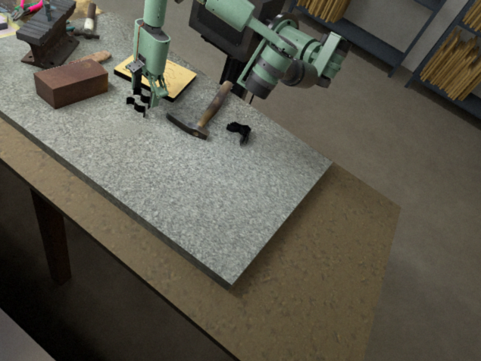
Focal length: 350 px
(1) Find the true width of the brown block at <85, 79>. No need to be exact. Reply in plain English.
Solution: I'd say 0.10 metres.
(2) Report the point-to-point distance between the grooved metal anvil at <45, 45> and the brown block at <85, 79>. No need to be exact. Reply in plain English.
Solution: approx 0.19 metres
